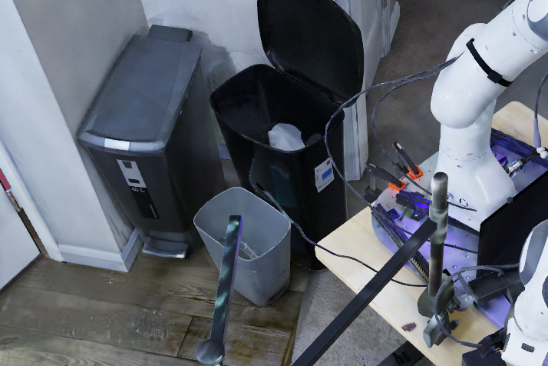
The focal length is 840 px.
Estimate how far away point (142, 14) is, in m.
2.59
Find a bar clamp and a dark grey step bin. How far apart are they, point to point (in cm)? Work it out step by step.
Bar clamp: pixel (369, 166), depth ≈ 198.8 cm
Dark grey step bin: pixel (172, 181), depth ≈ 244.2 cm
Gap across the image ≈ 58.8 cm
Depth gap = 244.2 - 198.8 = 45.4 cm
Distance = √(gap across the image² + depth gap²) = √(58.8² + 45.4²) = 74.3 cm
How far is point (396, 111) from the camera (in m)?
3.23
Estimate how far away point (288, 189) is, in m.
2.43
